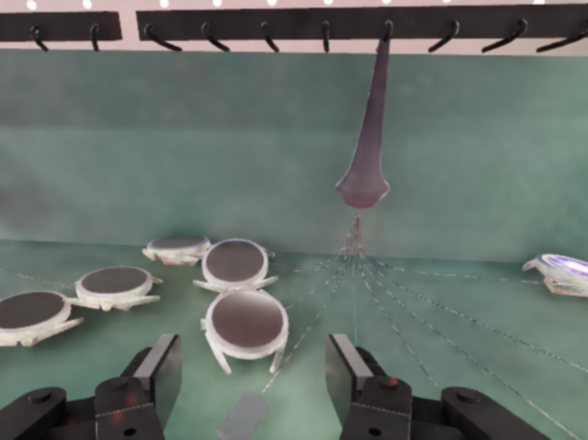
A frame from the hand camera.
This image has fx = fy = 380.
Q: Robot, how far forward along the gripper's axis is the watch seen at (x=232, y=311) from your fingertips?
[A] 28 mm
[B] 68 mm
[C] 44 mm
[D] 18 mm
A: [B]
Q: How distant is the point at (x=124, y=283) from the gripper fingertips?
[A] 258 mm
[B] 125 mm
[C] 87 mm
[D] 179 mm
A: [B]
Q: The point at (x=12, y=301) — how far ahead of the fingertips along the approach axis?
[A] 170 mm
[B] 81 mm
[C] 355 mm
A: [B]
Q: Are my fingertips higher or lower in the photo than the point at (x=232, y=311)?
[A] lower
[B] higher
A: [A]
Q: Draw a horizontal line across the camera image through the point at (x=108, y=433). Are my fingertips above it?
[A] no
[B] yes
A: [B]
